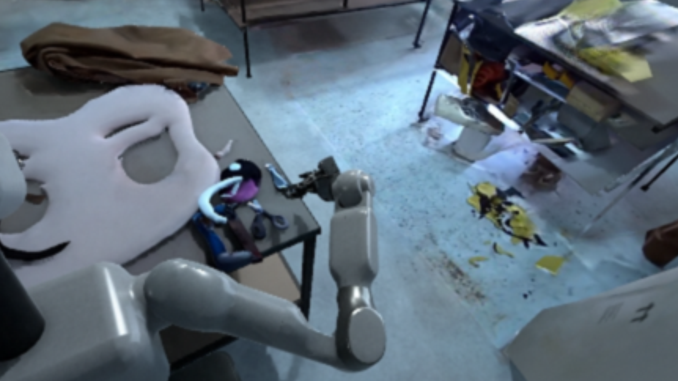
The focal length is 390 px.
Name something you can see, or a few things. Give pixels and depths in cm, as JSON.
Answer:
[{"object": "brown folded cloth", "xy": [145, 44], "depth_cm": 162.8}, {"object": "scissors", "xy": [261, 211], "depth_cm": 121.8}, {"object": "large pink sheet", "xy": [109, 203], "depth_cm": 116.0}]

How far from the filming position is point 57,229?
3.587ft

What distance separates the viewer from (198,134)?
1.43 m

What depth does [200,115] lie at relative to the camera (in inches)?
58.87

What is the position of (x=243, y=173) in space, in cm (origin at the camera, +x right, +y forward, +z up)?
(-31.9, 128.8, 5.4)

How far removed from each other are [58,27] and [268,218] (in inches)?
46.13

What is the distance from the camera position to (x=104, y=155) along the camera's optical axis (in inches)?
50.73

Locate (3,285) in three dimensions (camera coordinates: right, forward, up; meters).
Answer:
(-0.414, 0.486, -0.117)

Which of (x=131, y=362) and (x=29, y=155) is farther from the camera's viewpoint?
(x=29, y=155)

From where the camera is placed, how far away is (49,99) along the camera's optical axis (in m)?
1.47

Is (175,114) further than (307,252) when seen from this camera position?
Yes

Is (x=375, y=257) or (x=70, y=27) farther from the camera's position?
(x=70, y=27)

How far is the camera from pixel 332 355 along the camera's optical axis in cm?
73.0

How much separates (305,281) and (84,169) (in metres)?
0.81

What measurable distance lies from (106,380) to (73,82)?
1397mm

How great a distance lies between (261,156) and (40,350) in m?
0.92

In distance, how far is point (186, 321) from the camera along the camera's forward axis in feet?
2.08

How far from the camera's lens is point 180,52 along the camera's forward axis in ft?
5.33
